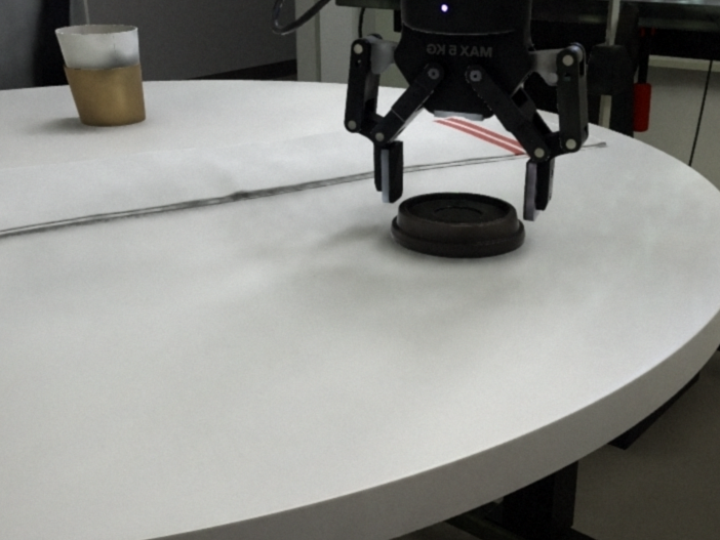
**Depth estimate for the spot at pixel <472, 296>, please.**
475 mm.

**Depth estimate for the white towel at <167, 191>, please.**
637 mm.

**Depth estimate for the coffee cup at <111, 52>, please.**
844 mm.

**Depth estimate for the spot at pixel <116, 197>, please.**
626 mm.

